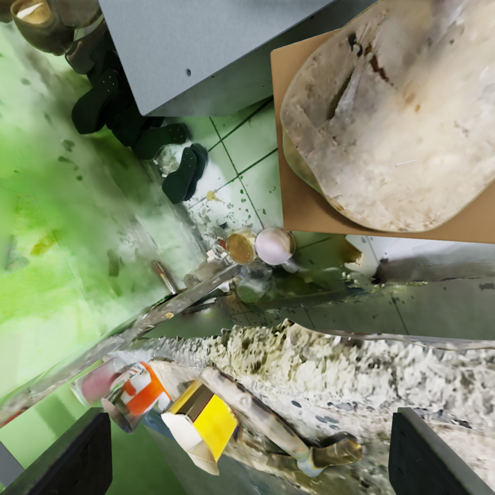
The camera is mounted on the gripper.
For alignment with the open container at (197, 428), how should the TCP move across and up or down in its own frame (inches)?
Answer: To line the gripper up with the open container at (197, 428) in its own frame, it should move 2.9 in to the left and 7.0 in down.
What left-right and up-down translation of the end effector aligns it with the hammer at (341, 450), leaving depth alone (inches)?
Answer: Aligning the claw with the hammer in the end effector's frame takes 3.3 in to the right and 5.6 in down.
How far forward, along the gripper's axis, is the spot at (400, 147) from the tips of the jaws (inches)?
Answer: The remaining forward travel before the fingers are even with the spot at (400, 147) is 6.6 in.
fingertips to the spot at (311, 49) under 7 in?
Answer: no
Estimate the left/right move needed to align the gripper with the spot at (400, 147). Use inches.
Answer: In the left-right direction, the spot at (400, 147) is displaced from the claw by 5.1 in to the right.
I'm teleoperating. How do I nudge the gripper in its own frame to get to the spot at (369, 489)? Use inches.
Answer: Measured from the fingertips in the gripper's frame, the spot at (369, 489) lies 5.0 in to the right, 8.5 in down and 7.3 in forward.
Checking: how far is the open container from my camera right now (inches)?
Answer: The z-distance from the camera to the open container is 13.0 in.
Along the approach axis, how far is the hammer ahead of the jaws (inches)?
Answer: The approach-axis offset between the TCP and the hammer is 6.2 in.
